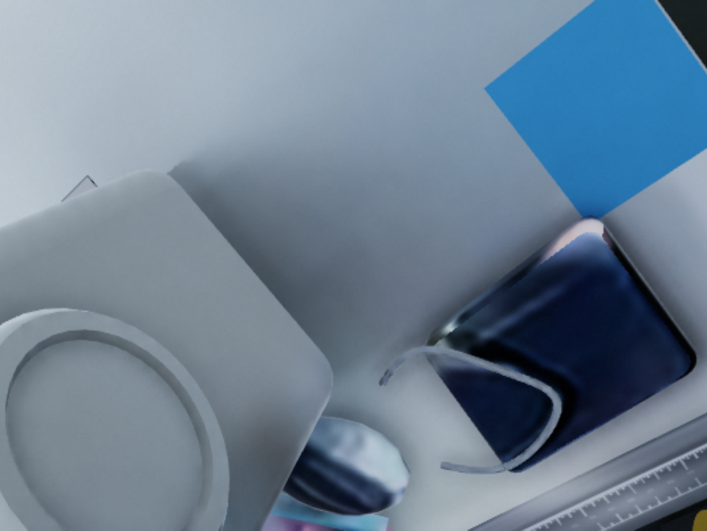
Prompt: Is it the case that the cable at [553, 396] is closer to the camera than the spot at pixel [177, 307]?
Response: No.

Prompt: Looking at this photo, what's the depth of the dark blue square case at [620, 348]? In centimeters, please.
Response: 29.7

Prompt: Judging from the image, how far is the spot at pixel [284, 375] from the dark blue square case at [620, 348]? In centimeters, please.
Response: 14.0

Prompt: How far do you reckon the cable at [553, 396] is from the spot at pixel [308, 355]? In centimeters, please.
Response: 10.8

